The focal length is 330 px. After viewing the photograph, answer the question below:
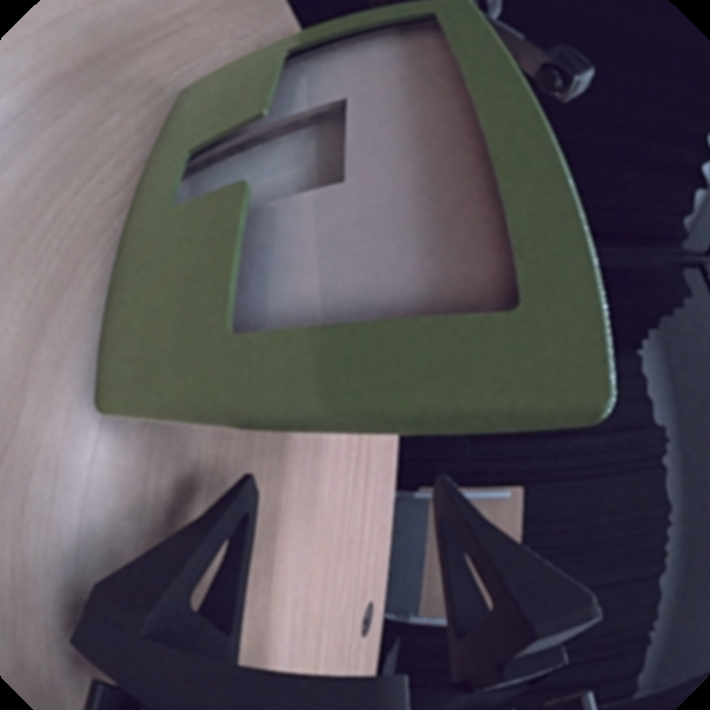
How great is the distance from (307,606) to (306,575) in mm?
29

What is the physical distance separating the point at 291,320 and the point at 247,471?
4.54 inches

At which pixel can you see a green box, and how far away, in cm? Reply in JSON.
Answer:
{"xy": [410, 167], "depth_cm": 6.1}

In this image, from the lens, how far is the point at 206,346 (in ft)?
0.203

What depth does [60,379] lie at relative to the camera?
0.221 ft

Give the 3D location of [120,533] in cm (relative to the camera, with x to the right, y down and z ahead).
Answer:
(-7.8, 5.9, 7.8)

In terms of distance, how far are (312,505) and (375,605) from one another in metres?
0.261

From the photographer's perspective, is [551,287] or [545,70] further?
[545,70]

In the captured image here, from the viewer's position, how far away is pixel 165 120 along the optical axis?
9.5cm

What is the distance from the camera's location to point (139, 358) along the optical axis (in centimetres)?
7.0

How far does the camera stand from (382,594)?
1.222 ft

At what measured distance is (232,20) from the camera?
121mm

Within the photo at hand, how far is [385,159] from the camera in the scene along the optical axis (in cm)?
6.3

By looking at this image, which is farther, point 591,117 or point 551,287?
point 591,117

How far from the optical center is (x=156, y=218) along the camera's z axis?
0.258ft

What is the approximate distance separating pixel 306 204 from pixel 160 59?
0.125 m

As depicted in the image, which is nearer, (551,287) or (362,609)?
(551,287)

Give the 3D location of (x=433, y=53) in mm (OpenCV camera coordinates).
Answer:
(23, -87, 65)
